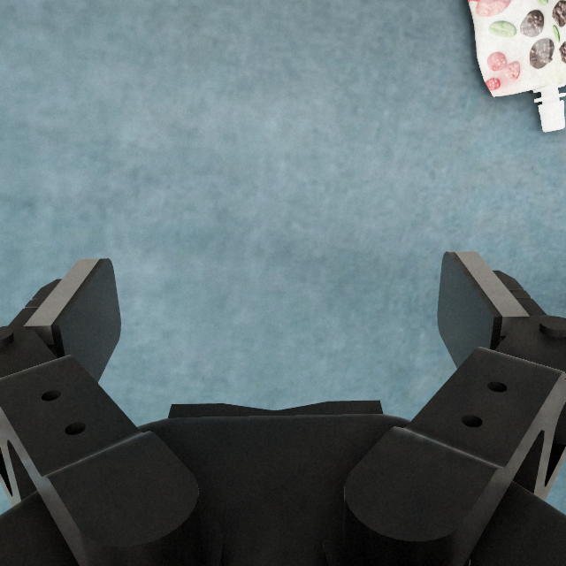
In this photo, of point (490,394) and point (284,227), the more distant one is point (284,227).
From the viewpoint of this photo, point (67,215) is 38.7 cm away.
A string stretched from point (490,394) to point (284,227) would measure 33.4 cm.
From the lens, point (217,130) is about 39.1 cm away.
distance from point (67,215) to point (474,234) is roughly 27.5 cm
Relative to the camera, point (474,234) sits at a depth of 42.6 cm.
